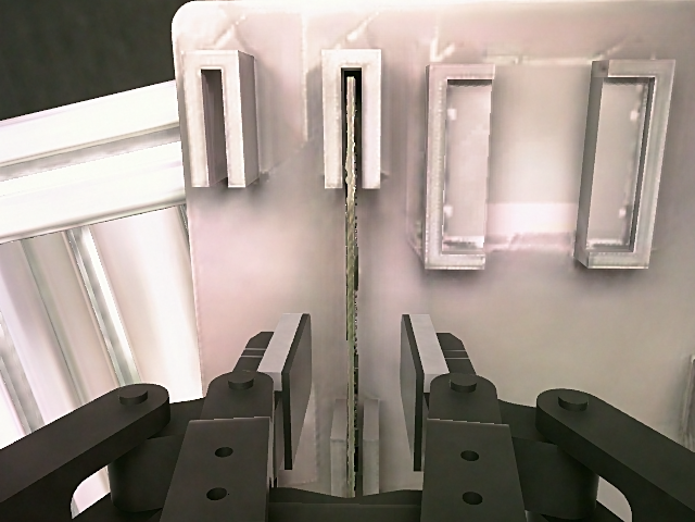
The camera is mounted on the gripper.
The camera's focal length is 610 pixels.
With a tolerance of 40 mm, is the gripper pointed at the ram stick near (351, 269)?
Yes
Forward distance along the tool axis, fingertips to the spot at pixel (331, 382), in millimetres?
45 mm
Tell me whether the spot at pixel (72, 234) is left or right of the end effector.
Left
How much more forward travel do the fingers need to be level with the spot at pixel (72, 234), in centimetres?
5.7 cm
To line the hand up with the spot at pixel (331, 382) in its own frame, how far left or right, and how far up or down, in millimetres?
9 mm left / 29 mm down
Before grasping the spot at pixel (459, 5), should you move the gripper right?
Yes
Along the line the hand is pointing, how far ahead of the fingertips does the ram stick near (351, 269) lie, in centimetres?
1.6 cm
